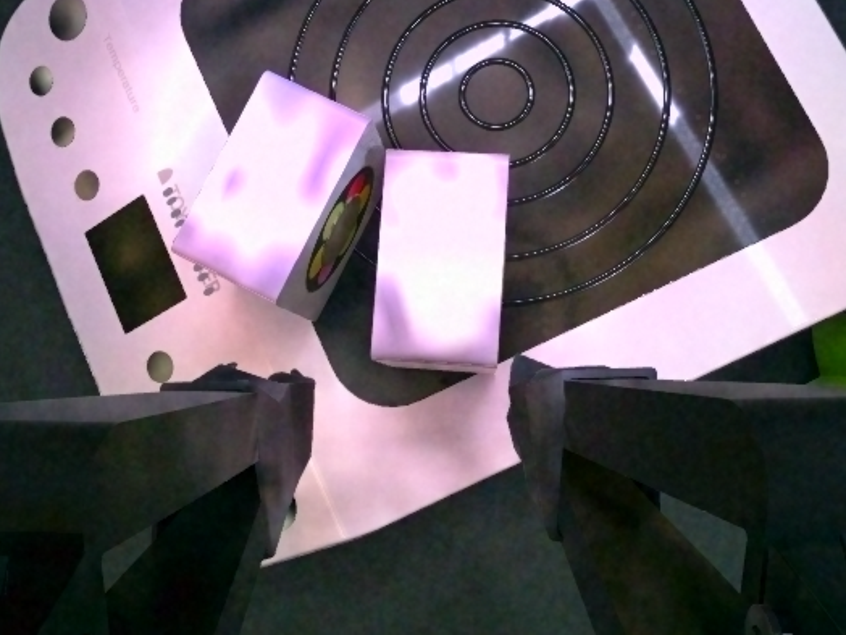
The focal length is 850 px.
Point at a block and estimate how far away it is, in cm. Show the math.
Pixel: (464, 241)
Edge pixels: (433, 369), (448, 151)
Span in the image = sqrt((448 - 433)^2 + (369 - 151)^2) = 219 px
Actual span: about 3.8 cm
Depth = focal length * actual span / span in the image = 850 * 3.8 / 219 = 14.7 cm
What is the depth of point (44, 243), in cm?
20.8
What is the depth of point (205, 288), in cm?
19.1
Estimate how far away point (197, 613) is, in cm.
9.9
